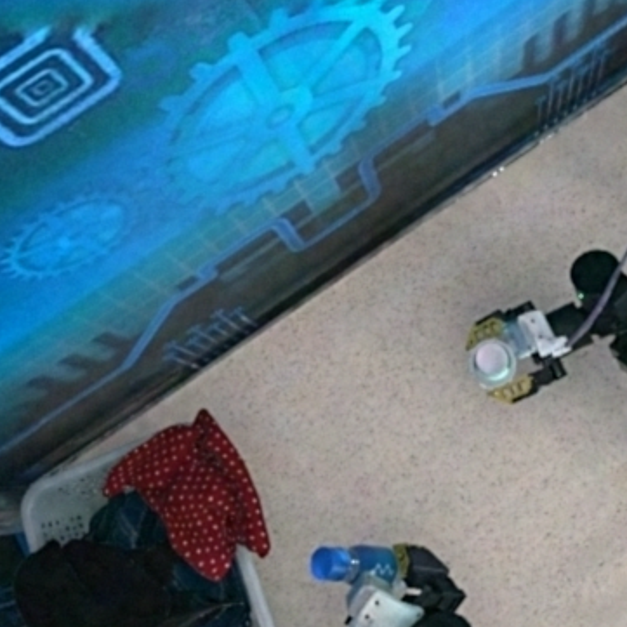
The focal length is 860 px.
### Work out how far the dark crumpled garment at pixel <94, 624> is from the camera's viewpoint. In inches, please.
about 41.8 inches

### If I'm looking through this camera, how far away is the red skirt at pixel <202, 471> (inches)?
about 42.6 inches

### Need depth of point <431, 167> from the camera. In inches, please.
about 44.7 inches

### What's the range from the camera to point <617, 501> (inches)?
about 44.2 inches

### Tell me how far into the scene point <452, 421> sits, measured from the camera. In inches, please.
about 46.5 inches

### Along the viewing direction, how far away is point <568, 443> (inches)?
about 45.2 inches

